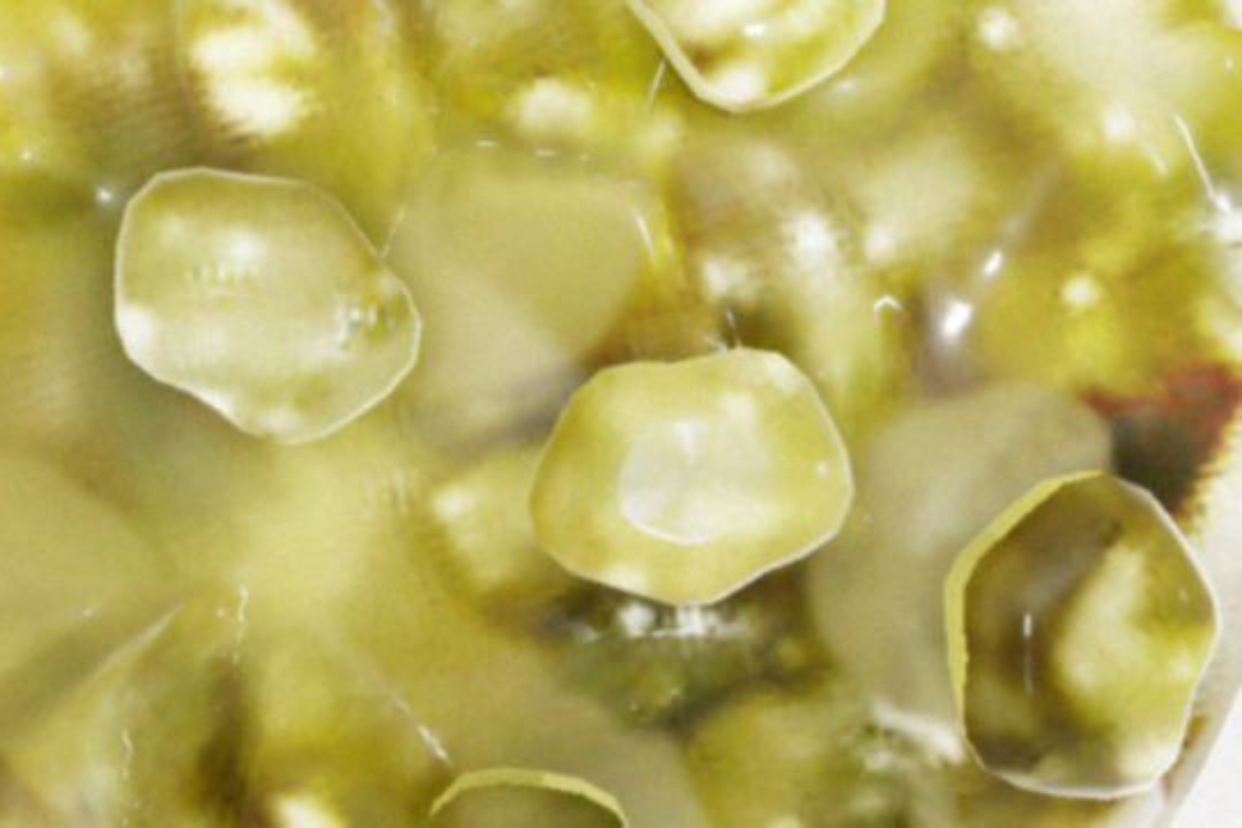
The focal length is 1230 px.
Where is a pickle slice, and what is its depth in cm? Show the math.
Pixel: (1118, 608)
Edges: (1083, 472), (1083, 798)
Apparent size = 798 - 472 = 326 px
Real size ≈ 2.9 cm
Distance from the camera = focal length * real size / apparent size = 1230 * 2.9 / 326 = 10.9 cm
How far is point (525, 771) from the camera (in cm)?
11.7
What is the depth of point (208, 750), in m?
0.119
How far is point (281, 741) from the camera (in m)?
0.115
